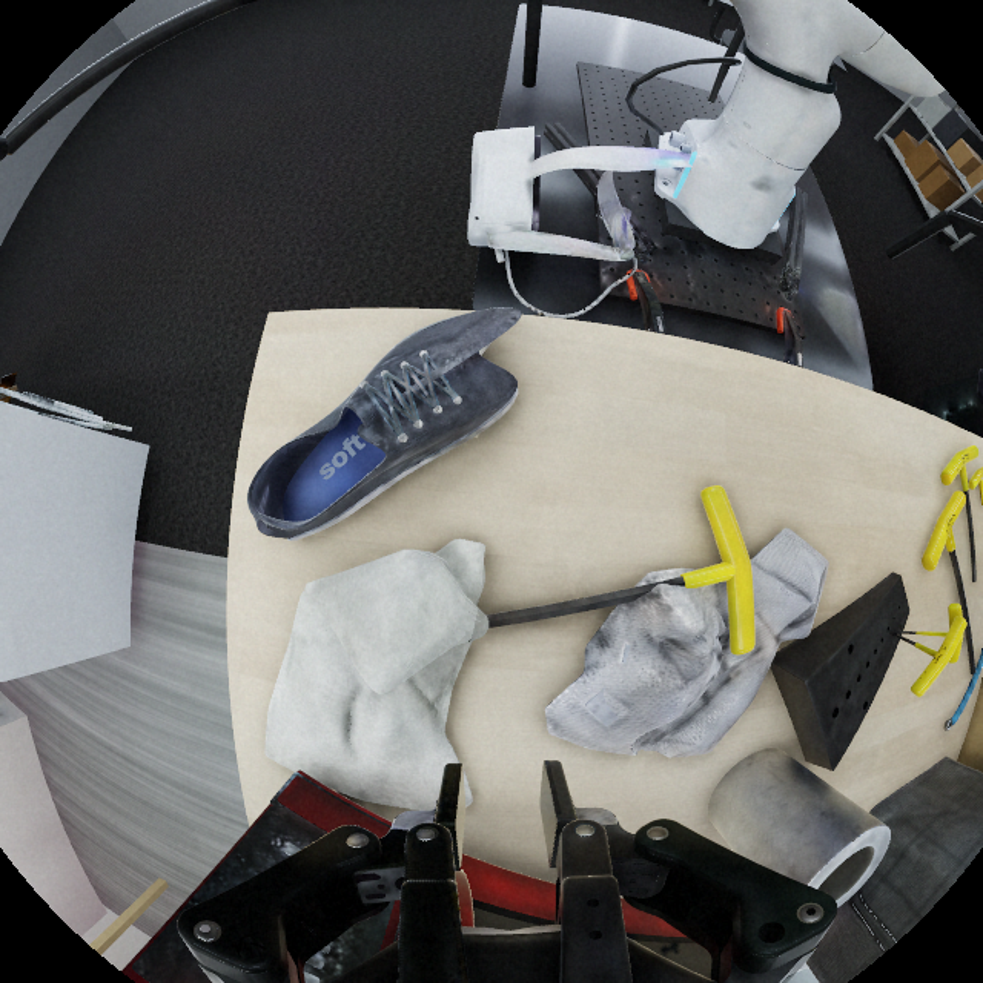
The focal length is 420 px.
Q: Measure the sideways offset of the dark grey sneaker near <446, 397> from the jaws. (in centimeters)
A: Left 3.3 cm.
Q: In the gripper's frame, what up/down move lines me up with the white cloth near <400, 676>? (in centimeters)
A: Up 1.1 cm.
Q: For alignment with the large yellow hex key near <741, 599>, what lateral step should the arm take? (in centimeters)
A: Right 18.2 cm.
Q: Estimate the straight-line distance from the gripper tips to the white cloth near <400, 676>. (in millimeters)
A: 101 mm.
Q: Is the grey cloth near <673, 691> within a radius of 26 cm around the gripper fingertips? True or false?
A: True.
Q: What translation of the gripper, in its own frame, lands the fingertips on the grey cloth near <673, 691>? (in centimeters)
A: Right 11.7 cm, then down 1.8 cm, then forward 11.4 cm.
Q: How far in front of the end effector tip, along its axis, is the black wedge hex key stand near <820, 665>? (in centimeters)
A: 12.6 cm.
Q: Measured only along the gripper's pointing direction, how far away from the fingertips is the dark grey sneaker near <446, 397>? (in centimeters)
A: 11.9 cm.
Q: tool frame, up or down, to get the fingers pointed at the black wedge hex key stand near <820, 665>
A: Down.
